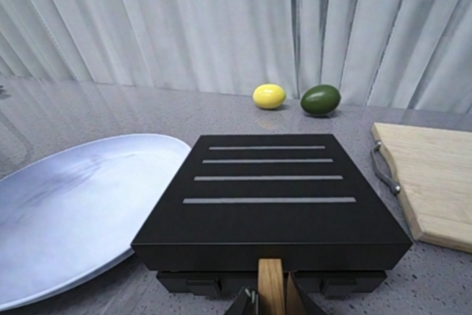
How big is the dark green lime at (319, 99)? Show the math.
Real size: about 6.8 cm
Edges: (309, 89), (332, 111)
Size in the image = sqrt((332 - 309)^2 + (111 - 89)^2) = 32 px
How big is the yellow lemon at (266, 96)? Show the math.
Real size: about 7.8 cm
Edges: (253, 96), (285, 96)
Size in the image = 285 - 253 = 32 px
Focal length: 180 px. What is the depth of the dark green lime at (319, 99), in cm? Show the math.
Distance = focal length * real size / size in the image = 180 * 6.8 / 32 = 38.2 cm
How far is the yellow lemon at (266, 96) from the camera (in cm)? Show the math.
Distance = focal length * real size / size in the image = 180 * 7.8 / 32 = 43.9 cm
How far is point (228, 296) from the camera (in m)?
0.137
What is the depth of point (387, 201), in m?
0.208
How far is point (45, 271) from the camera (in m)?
0.148
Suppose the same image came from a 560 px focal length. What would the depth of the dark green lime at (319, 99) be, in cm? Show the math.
Distance = focal length * real size / size in the image = 560 * 6.8 / 32 = 119.0 cm
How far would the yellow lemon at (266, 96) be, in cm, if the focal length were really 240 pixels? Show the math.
Distance = focal length * real size / size in the image = 240 * 7.8 / 32 = 58.5 cm
